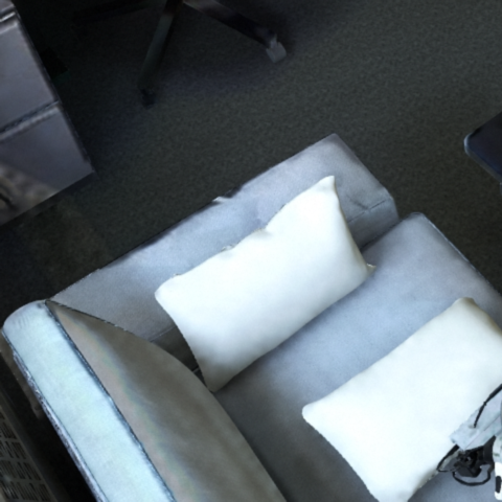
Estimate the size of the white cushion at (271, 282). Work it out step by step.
Real size ≈ 39.3 cm
Edge pixels: (185, 339), (350, 232)
Size in pixels = √((350 − 185)² + (339 − 232)²) = 197 px
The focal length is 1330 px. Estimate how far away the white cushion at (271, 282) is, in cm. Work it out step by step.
Distance = focal length × real size ÷ size in pixels = 1330 × 39.3 ÷ 197 = 265.3 cm
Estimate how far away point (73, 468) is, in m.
2.841
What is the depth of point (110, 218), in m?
3.585
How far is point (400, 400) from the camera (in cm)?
250.8
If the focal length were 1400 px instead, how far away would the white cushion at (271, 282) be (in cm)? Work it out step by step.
Distance = focal length × real size ÷ size in pixels = 1400 × 39.3 ÷ 197 = 279.3 cm
